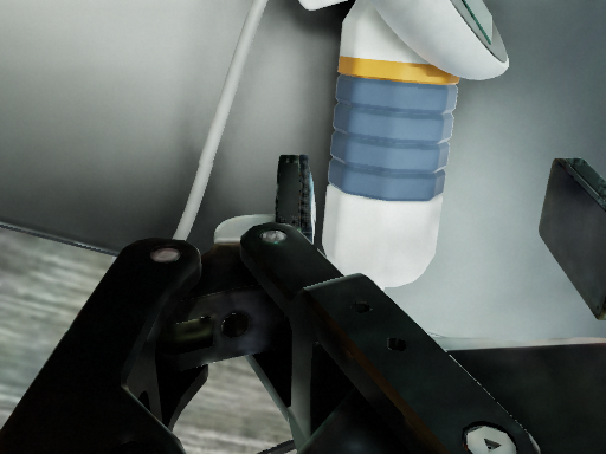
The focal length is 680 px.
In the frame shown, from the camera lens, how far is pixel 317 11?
0.655 feet

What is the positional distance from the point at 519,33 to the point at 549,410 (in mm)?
168

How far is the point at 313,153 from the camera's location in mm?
208

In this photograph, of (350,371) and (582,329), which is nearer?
(350,371)

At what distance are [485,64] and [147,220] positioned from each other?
0.101 metres

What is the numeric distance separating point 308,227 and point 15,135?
94 millimetres

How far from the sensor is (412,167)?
0.182m

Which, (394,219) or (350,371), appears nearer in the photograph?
(350,371)

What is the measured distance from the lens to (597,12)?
0.234m

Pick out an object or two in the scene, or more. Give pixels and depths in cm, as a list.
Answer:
- hand controller [404, 186]: 18.3 cm

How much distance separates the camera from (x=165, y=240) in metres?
0.119

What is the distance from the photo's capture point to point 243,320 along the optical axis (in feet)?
0.407

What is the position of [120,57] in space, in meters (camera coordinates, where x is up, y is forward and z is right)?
(0.046, 0.183, -0.049)

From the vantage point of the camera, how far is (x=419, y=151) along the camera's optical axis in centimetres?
18.2

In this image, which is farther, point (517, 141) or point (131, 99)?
point (517, 141)

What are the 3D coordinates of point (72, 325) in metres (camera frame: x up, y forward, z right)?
(-0.014, 0.097, -0.033)

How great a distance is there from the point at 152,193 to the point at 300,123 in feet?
0.160

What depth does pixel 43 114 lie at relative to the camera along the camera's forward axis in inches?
7.06
